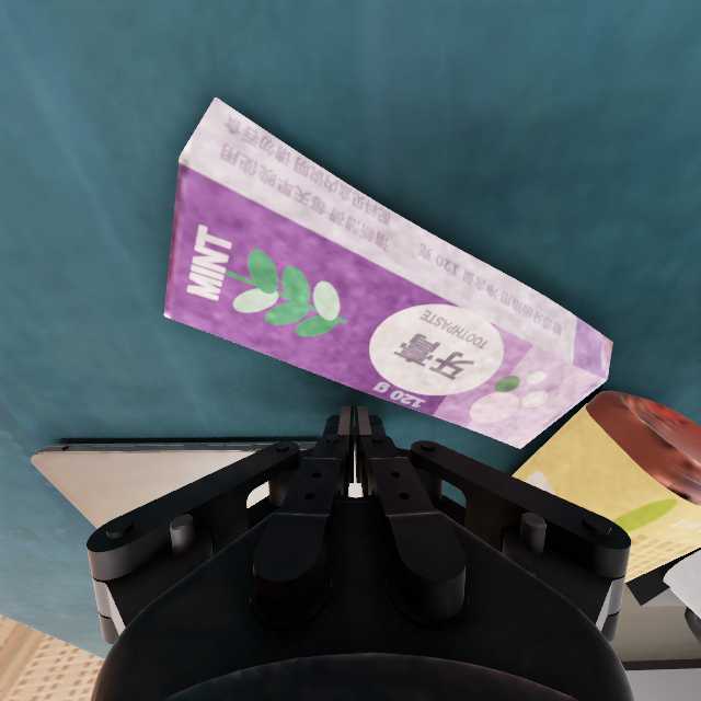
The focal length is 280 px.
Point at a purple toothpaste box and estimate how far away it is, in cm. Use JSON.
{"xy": [348, 312], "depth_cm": 10.4}
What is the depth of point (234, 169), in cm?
8.2
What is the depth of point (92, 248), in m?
0.113
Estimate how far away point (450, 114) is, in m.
0.091
